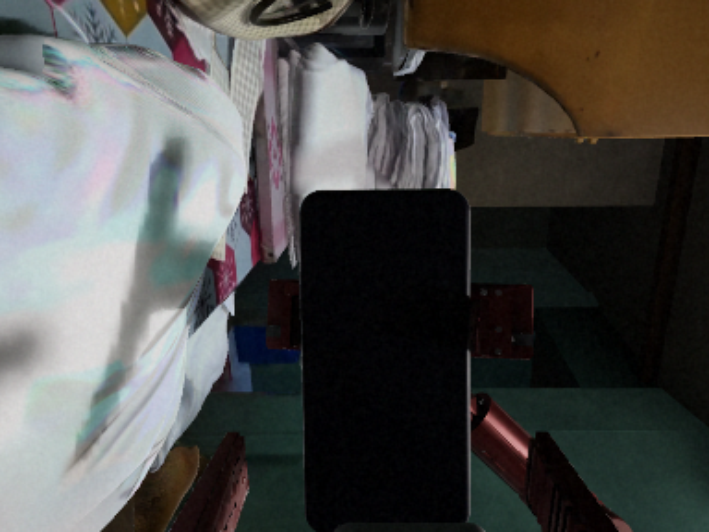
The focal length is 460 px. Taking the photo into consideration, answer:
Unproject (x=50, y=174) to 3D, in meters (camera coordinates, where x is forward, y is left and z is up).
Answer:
(0.166, 0.108, 0.033)

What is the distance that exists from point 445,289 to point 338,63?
83.7 centimetres

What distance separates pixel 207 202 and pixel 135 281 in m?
0.058

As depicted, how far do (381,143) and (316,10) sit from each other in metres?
0.634

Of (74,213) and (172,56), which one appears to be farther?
(172,56)

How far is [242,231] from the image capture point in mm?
756

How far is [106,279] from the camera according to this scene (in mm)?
198

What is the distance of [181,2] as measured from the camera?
0.469 metres

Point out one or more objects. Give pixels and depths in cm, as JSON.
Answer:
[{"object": "smartphone", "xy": [416, 433], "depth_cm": 19.2}]

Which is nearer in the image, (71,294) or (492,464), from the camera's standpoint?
(71,294)

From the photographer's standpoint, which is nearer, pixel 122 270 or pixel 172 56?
pixel 122 270

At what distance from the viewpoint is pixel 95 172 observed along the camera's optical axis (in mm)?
180

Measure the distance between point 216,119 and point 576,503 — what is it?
0.877 feet

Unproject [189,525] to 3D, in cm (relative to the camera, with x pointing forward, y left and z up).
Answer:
(11.4, 4.0, -6.4)

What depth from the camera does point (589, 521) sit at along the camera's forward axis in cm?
11.1

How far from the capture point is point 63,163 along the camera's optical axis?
16.9 cm

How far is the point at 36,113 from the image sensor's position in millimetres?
158

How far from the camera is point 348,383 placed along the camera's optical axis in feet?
0.631
